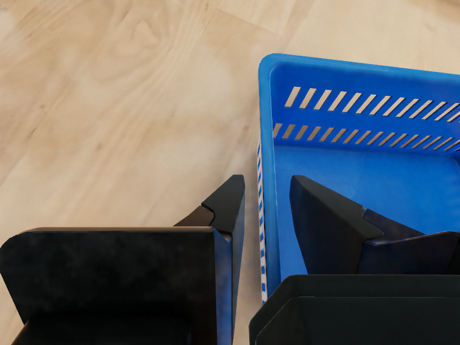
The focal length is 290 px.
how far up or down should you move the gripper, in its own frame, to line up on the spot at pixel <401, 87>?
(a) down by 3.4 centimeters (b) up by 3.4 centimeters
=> (b)
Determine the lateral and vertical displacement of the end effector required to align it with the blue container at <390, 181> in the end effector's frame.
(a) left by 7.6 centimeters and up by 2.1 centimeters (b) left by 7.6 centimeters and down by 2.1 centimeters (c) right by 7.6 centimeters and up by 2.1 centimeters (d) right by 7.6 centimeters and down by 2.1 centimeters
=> (d)
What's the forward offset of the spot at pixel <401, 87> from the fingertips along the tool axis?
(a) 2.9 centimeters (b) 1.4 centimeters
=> (a)
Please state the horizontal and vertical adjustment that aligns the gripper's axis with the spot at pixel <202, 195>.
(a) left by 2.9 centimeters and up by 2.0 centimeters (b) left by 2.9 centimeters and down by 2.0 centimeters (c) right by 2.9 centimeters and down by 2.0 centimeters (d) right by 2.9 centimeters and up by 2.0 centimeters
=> (b)
